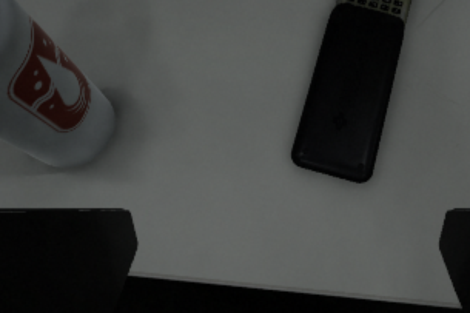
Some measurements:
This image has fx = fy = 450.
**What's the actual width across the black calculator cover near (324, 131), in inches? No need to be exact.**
Measured across, the black calculator cover near (324, 131) comes to 3 inches.

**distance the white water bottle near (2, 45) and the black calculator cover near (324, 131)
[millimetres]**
Measured point to point, the white water bottle near (2, 45) and the black calculator cover near (324, 131) are 289 millimetres apart.

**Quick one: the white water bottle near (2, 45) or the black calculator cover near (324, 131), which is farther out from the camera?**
In terms of distance to the camera, between the black calculator cover near (324, 131) and the white water bottle near (2, 45) the larger belongs to the black calculator cover.

